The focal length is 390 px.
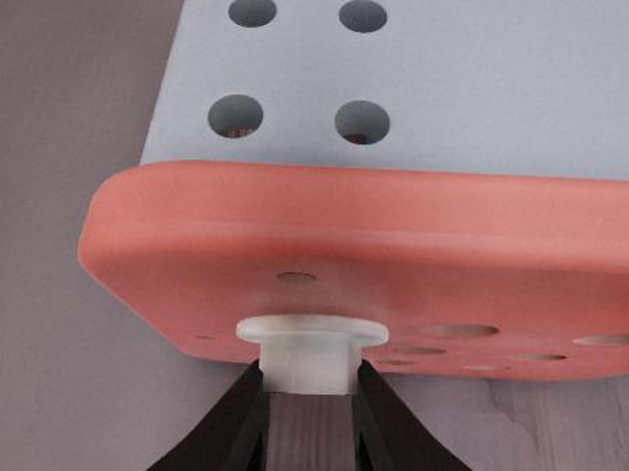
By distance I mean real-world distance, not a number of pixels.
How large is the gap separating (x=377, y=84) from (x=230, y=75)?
0.080ft

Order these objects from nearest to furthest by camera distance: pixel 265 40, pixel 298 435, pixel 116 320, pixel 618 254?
1. pixel 618 254
2. pixel 265 40
3. pixel 298 435
4. pixel 116 320

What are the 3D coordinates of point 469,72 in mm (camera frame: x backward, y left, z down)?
(-65, -26, -27)

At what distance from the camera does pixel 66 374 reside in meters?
0.192

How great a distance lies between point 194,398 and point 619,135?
19.0 centimetres

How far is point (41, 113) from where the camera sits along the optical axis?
257 mm

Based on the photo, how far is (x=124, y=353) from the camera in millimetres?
196

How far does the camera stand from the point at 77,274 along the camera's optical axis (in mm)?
213

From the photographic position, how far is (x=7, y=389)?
0.190 metres

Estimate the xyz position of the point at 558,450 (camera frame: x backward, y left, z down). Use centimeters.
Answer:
(-17.8, -11.1, 9.8)

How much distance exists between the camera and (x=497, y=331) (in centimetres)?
8.5

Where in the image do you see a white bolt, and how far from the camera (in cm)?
[308,353], 7.4 cm

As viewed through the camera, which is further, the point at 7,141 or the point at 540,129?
the point at 7,141

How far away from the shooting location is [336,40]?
0.222 ft

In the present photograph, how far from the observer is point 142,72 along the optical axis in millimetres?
270

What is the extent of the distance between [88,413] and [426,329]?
0.175 m

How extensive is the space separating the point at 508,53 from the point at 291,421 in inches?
6.78

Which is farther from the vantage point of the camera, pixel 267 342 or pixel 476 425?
pixel 476 425
